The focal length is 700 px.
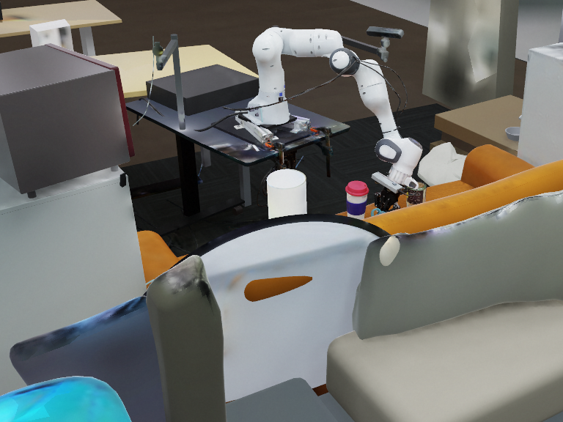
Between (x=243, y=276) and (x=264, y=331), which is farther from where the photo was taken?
(x=264, y=331)

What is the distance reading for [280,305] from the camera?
205.8 cm

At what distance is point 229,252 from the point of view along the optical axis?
186.2 cm

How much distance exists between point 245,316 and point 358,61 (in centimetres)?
121.1

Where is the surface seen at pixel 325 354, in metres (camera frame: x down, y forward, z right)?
(0.474, 2.297, 0.146)

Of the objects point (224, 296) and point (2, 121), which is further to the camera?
point (224, 296)

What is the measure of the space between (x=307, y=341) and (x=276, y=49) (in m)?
1.227

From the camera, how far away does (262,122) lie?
3007mm

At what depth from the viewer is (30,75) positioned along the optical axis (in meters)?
1.867

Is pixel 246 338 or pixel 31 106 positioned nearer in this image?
pixel 31 106

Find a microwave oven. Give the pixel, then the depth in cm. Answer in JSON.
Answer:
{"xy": [8, 106], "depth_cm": 173.2}

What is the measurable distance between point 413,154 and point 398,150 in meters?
0.060

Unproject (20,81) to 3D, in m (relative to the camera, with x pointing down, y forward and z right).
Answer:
(-0.330, 1.818, -0.663)

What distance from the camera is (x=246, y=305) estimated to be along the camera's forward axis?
6.551ft

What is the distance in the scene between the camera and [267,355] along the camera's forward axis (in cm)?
216.6

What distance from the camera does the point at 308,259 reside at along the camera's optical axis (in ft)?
6.551

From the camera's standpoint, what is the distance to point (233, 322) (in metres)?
2.015

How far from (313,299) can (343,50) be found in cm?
110.7
